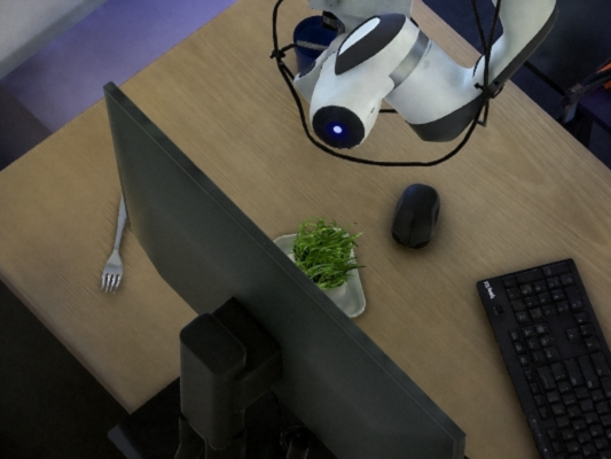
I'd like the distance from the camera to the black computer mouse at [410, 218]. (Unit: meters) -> roughly 3.37 m
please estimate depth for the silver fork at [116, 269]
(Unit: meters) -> roughly 3.36 m
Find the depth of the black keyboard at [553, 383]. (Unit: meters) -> roughly 3.27 m
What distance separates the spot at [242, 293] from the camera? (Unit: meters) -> roughly 2.90 m
